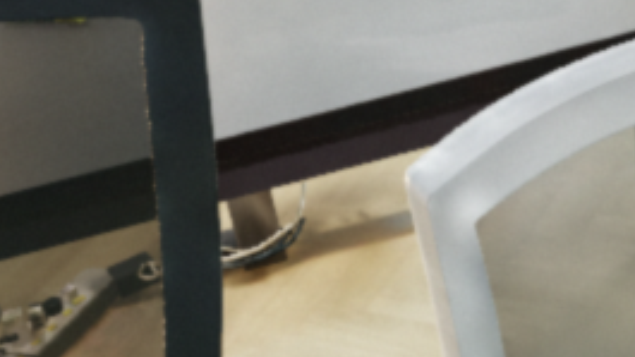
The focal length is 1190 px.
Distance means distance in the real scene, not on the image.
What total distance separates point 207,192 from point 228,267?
1.389 m

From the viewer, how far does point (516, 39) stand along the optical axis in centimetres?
106.0

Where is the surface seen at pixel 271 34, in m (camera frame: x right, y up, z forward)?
(-0.045, 0.142, 1.178)

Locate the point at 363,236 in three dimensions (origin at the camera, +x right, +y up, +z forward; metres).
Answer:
(0.084, -0.106, 2.192)

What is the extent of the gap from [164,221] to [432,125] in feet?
1.261

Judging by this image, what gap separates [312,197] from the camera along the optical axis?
2.345 metres

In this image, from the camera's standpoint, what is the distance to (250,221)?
212.1 centimetres

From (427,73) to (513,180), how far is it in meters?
0.271

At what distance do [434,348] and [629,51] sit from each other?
1.098 metres

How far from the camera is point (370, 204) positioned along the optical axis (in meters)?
2.281

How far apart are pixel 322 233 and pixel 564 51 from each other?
123.5cm

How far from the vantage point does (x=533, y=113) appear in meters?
0.801

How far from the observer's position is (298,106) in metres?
1.029

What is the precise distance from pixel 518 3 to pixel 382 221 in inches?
44.25

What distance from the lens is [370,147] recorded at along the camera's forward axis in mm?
1067

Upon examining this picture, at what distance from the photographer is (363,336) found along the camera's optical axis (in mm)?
1936

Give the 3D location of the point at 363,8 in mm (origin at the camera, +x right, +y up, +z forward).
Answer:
(46, 170, 1191)

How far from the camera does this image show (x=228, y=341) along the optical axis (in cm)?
199.6
